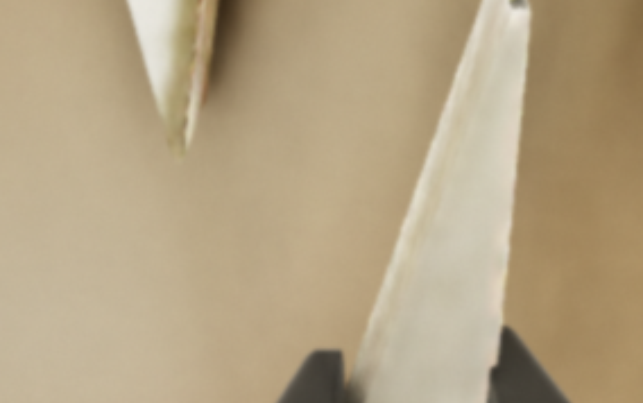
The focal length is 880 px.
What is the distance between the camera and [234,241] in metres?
0.115

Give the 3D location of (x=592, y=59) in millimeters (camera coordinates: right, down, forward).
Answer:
(30, -16, 95)

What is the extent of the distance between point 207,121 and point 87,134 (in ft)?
0.048

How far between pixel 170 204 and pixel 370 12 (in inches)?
1.42

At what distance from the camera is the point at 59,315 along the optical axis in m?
0.125

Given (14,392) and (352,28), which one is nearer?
(352,28)

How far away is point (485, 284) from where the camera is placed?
0.217 feet

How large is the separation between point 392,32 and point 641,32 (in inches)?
1.06

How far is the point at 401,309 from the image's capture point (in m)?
0.069

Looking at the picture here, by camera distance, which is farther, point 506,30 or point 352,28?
point 352,28

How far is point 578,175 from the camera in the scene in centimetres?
10.4

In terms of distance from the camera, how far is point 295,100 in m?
0.102

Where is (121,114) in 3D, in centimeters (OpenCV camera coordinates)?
(-2.3, -1.0, 10.5)

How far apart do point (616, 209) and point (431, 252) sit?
0.050 metres

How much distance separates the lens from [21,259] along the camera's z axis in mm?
120

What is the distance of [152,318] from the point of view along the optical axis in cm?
12.4

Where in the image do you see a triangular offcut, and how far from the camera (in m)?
(458, 318), 0.068 m
